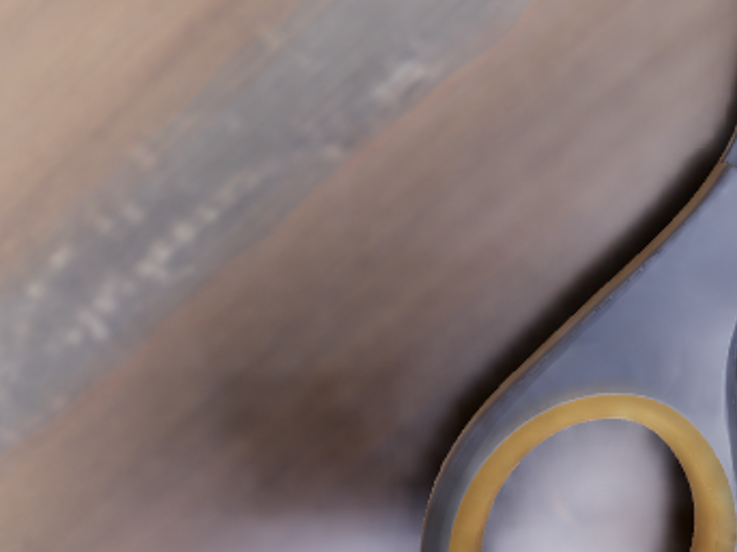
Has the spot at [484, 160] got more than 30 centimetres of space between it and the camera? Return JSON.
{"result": false}
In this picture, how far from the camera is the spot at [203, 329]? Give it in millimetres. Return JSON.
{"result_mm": 151}
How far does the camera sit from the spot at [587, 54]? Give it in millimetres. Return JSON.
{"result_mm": 141}
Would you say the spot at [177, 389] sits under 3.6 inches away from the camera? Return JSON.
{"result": false}
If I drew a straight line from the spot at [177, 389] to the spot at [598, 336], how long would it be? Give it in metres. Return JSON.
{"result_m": 0.060}
